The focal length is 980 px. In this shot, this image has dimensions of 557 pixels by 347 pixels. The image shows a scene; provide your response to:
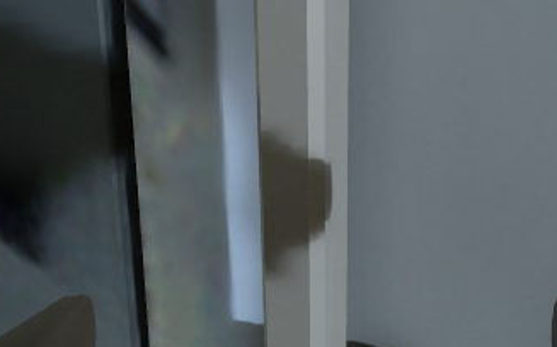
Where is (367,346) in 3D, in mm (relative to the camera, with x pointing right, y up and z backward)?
(16, -30, -170)

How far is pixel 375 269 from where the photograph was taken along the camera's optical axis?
16.4 centimetres

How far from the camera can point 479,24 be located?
141 millimetres

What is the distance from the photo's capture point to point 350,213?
6.42 inches

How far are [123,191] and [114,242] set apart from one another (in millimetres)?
11

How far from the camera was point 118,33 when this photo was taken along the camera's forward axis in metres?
0.184

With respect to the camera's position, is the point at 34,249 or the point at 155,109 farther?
the point at 34,249

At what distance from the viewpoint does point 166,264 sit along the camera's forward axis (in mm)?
190

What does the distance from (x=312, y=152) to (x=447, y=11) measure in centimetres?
3.6

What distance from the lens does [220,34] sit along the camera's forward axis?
0.545 feet

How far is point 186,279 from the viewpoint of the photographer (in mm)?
188

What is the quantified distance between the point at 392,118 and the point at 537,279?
34mm

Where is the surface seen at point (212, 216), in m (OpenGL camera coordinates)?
(-0.012, -0.008, -0.180)

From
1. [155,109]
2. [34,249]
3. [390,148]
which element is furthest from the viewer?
[34,249]

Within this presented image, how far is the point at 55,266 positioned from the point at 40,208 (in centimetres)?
1.3

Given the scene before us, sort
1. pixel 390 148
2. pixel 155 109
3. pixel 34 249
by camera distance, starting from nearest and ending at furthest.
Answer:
pixel 390 148
pixel 155 109
pixel 34 249

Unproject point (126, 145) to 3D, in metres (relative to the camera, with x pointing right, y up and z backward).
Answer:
(-0.029, 0.005, -0.191)

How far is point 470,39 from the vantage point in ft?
0.466

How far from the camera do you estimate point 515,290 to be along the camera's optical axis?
15.1cm

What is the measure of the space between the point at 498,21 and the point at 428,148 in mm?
23

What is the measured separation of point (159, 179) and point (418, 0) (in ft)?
0.210

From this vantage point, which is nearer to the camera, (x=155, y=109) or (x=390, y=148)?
(x=390, y=148)
